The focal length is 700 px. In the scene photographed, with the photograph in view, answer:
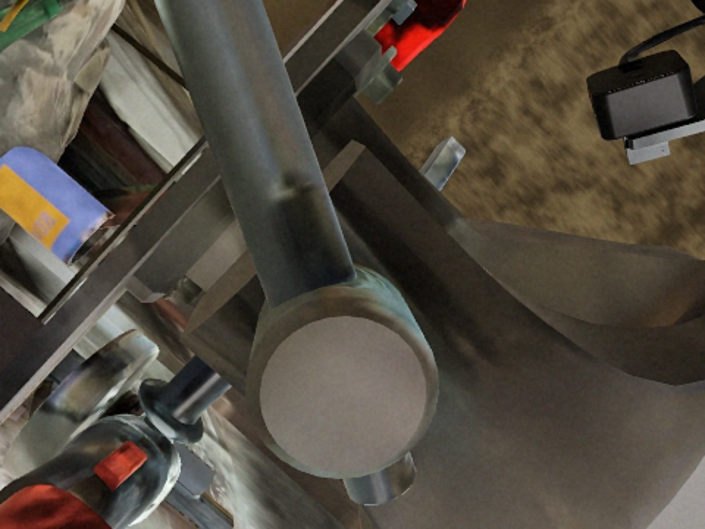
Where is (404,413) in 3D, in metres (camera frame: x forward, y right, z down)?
(0.134, 0.010, 0.028)

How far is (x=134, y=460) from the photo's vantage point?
1.323 ft

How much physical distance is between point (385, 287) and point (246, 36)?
0.058 metres

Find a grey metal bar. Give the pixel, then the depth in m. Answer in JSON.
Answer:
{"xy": [445, 153], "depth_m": 0.568}

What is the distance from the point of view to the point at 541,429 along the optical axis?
0.183m

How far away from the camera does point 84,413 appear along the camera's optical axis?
1.396 ft

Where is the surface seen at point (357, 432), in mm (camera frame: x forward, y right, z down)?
(134, 1, 32)

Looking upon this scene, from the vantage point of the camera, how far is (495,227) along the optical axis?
1.076 ft

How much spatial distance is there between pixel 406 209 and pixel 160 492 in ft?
1.132

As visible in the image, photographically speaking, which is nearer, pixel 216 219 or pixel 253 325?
pixel 253 325

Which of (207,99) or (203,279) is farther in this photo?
(203,279)

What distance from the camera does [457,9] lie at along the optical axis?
0.399 m

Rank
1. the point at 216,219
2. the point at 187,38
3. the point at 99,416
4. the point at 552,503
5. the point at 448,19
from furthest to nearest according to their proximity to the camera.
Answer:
1. the point at 99,416
2. the point at 448,19
3. the point at 216,219
4. the point at 552,503
5. the point at 187,38

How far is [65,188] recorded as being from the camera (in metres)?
0.723

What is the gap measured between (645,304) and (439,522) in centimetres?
14.8

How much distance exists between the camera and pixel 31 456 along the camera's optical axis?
0.426m

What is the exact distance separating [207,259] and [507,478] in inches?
5.83

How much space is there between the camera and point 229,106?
13.0 centimetres
